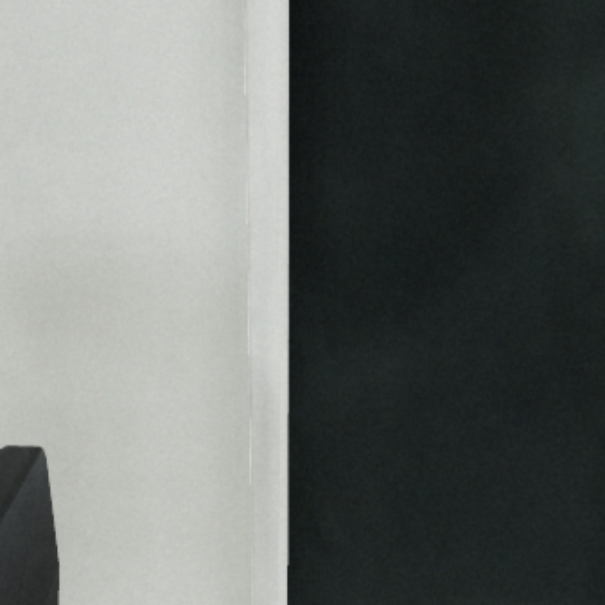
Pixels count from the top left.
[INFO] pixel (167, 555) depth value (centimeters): 19
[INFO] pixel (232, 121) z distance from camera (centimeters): 16
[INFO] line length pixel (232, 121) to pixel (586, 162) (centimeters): 4
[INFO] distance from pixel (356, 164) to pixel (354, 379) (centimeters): 3
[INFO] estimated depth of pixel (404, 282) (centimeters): 17
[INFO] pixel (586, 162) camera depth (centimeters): 16
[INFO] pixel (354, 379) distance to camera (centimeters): 18
